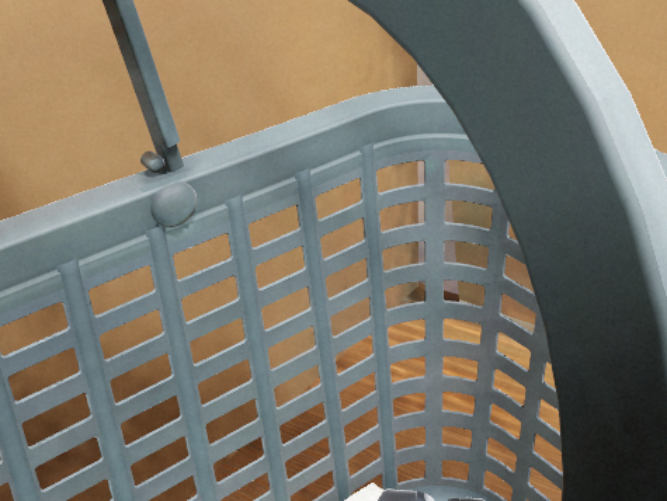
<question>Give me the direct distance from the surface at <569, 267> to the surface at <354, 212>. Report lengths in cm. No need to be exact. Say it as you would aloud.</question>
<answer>thirty-six centimetres</answer>
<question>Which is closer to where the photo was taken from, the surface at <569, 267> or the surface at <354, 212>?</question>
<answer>the surface at <569, 267></answer>
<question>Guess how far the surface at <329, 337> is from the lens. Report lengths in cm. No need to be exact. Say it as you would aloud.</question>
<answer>forty-seven centimetres</answer>
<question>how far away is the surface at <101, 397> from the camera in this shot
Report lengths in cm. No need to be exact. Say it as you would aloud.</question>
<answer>forty centimetres</answer>
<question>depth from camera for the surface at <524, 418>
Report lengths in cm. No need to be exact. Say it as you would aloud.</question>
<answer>forty-nine centimetres</answer>
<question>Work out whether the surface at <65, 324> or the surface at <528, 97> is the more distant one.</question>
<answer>the surface at <65, 324></answer>
